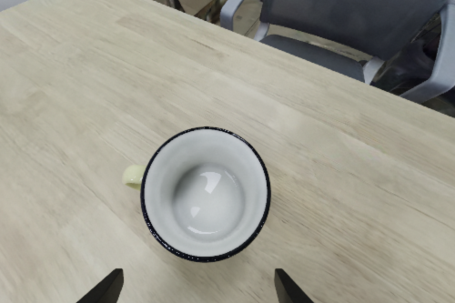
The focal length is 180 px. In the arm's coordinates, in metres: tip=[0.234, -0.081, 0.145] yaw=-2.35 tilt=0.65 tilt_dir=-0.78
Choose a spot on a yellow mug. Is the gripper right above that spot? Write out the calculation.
Yellow mug: at (203, 188)
Spot straight below the gripper: (205, 256)
Error right in the picture ≈ -0.004 m
Error up in the picture ≈ 0.064 m
Picture right, in the arm's axes = (cos(yaw), sin(yaw)) = (cos(-2.35), sin(-2.35)) = (-0.703, -0.711)
Picture up, in the arm's axes = (-sin(yaw), cos(yaw)) = (0.711, -0.703)
Move = error right × picture right + error up × picture up = -0.004 × (-0.703, -0.711) + 0.064 × (0.711, -0.703) = (0.048, -0.042) m
Target = tip + move = (0.234, -0.081) + (0.048, -0.042) = (0.282, -0.123) m
Distance to move = √(0.048² + (-0.042)²) = 0.064 m
Lined up (within 0.02 m)? 0.064 ≥ 0.02, so no
